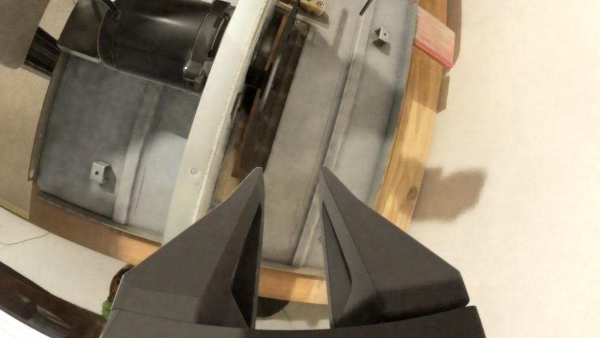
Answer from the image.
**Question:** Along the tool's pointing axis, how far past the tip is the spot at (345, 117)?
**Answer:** The spot at (345, 117) is 29.7 cm ahead.

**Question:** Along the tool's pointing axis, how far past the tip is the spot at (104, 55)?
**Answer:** The spot at (104, 55) is 17.9 cm ahead.

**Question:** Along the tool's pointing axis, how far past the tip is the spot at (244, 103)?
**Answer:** The spot at (244, 103) is 27.6 cm ahead.

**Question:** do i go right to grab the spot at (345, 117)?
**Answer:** yes

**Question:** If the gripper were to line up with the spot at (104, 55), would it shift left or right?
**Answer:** Looks like left.

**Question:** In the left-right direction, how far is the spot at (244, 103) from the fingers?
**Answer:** Probably 6.6 cm to the left.

